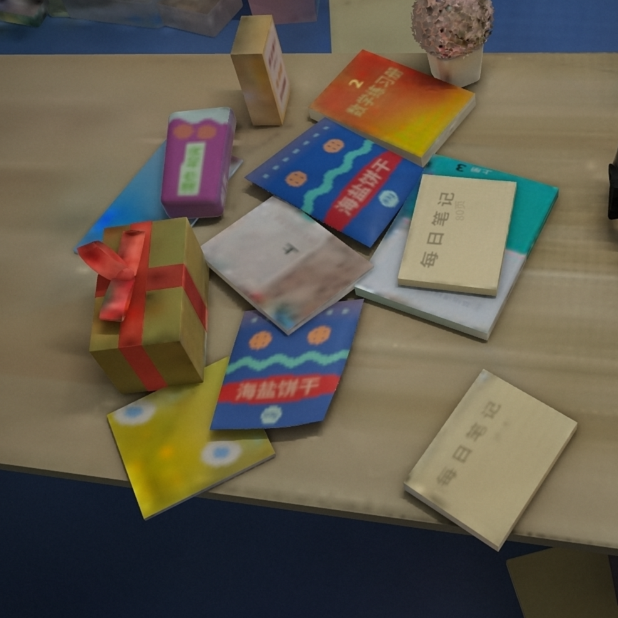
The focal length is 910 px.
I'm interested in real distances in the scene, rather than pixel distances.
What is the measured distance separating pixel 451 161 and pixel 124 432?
63.1cm

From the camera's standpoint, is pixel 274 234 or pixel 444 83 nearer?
pixel 274 234

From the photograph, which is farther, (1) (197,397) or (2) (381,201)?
(2) (381,201)

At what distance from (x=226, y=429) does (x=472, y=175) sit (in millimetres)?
531

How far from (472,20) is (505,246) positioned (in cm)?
36.3

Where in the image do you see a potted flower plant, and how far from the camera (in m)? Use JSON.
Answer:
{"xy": [445, 29], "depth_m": 1.385}

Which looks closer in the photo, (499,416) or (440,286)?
(499,416)

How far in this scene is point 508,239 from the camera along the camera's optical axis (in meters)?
1.30

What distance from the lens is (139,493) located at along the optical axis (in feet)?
3.94

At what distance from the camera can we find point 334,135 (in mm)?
1457

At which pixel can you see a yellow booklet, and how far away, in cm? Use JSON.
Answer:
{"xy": [161, 468], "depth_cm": 121.4}

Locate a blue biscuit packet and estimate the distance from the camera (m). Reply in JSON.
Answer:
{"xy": [319, 350], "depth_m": 1.251}

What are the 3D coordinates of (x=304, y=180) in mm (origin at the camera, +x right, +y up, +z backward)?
(-7, 198, -1412)

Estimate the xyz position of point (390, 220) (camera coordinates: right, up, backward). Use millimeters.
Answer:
(121, 131, -1356)

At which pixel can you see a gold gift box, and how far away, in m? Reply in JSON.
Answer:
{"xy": [150, 304], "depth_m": 1.220}

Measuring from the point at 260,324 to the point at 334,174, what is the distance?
0.910ft

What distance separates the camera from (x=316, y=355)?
1246 millimetres

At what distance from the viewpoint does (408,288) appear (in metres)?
1.28

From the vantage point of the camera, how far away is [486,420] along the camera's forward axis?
1.15 m

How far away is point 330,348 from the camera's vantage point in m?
1.25

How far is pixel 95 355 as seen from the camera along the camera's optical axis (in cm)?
120.4
